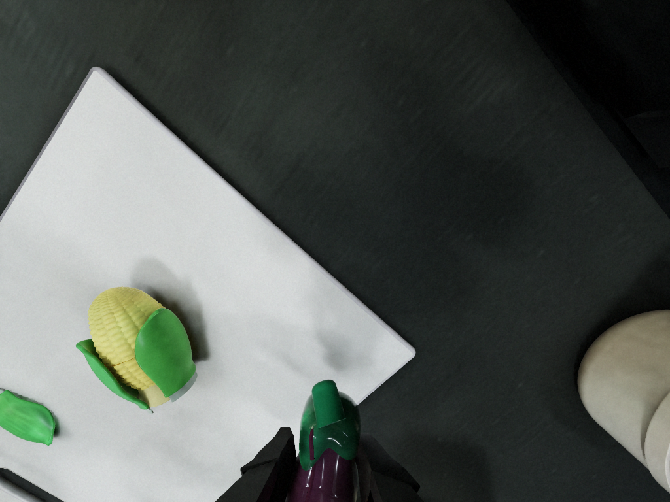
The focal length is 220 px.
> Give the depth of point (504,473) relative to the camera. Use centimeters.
~19.9 centimeters
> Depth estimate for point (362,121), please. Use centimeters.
~14.1 centimeters
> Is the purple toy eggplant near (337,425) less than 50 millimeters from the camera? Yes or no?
No
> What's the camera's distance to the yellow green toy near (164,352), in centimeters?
~13.3 centimeters
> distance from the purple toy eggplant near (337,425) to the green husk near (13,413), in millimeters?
~260 millimeters
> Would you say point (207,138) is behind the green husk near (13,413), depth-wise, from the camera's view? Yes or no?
No
